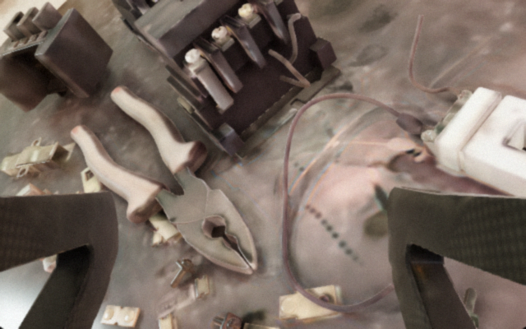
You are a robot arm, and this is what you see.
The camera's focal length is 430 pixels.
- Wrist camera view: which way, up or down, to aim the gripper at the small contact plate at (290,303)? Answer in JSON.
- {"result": "down"}
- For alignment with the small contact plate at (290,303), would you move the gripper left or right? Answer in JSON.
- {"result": "right"}
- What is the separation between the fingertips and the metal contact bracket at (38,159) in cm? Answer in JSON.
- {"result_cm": 30.5}
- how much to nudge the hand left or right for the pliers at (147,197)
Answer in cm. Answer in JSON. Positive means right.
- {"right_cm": -6.5}
